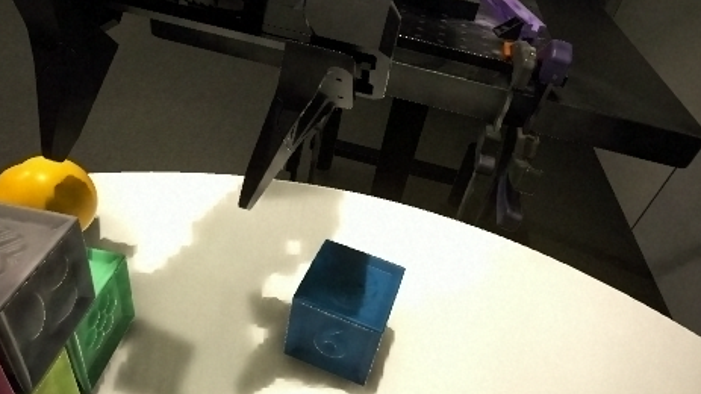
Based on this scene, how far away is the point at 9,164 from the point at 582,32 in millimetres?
1638

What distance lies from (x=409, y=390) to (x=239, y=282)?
134 millimetres

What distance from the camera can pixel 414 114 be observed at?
30.39 inches

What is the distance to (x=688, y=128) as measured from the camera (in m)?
0.48

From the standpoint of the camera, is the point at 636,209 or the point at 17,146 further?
the point at 636,209

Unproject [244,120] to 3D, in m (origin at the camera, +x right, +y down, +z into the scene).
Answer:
(-0.438, -0.316, 1.960)

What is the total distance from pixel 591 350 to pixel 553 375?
0.04m

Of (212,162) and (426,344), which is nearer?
(426,344)

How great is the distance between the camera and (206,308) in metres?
0.31

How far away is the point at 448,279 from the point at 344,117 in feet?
5.94

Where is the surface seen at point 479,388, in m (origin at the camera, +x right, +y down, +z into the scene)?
(0.081, 0.121, 0.298)

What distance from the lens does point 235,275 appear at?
0.34 meters

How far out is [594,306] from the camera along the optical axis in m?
0.37

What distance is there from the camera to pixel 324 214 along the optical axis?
0.41 metres

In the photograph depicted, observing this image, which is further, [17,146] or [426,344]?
[17,146]

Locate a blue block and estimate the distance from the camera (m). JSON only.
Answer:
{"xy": [359, 312], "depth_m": 0.265}

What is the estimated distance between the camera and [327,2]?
0.19m

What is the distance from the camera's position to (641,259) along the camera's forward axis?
165.7 cm
